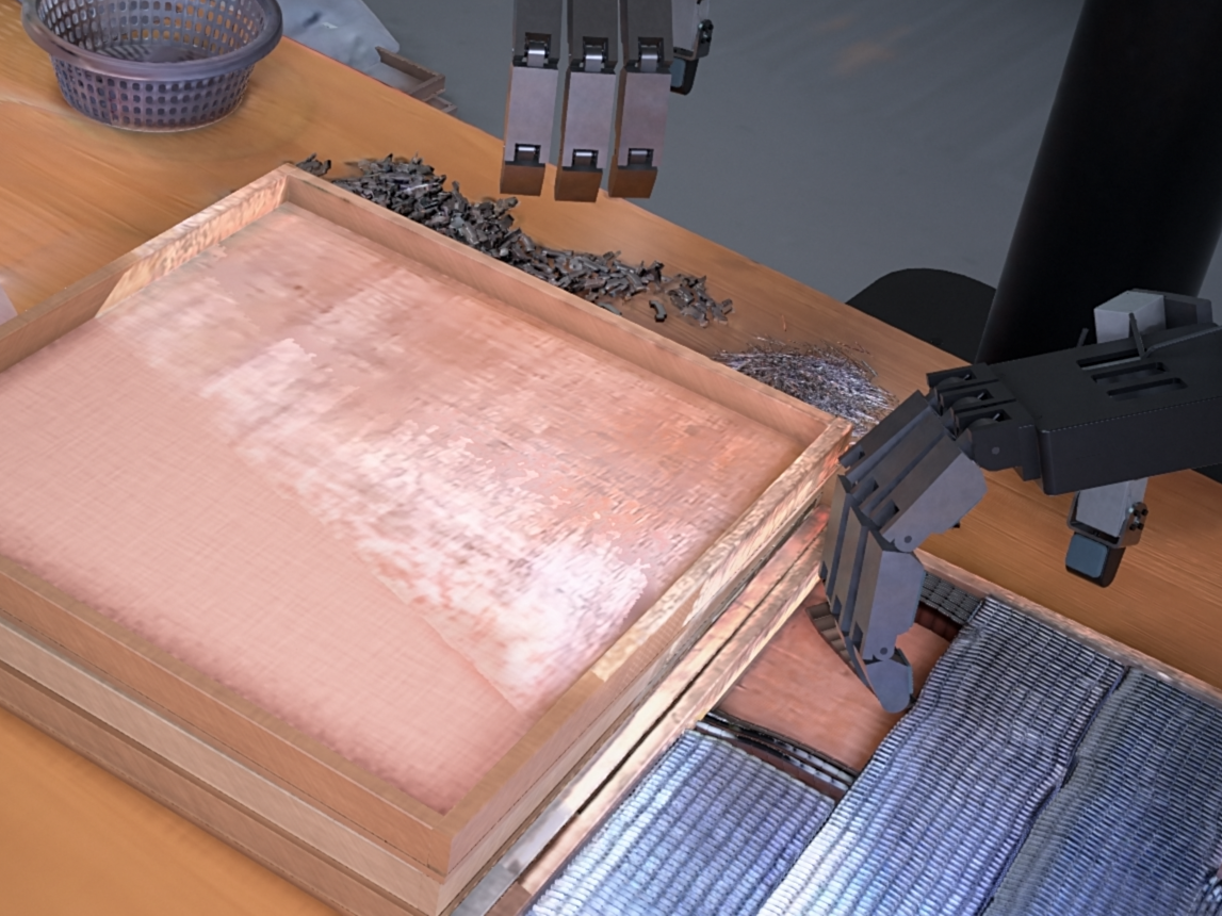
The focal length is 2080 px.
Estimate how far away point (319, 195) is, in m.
1.285
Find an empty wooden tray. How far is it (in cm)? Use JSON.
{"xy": [369, 517], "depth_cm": 106.9}
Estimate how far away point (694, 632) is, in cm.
107.2
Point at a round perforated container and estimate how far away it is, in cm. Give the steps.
Location: (135, 102)
Edges: (35, 42), (279, 42)
Size in the image = 279 - 35 = 244 px
Actual size ≈ 16.8 cm
Depth = focal length * actual size / size in the image = 2080 * 16.8 / 244 = 143.2 cm
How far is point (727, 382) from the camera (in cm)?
117.4
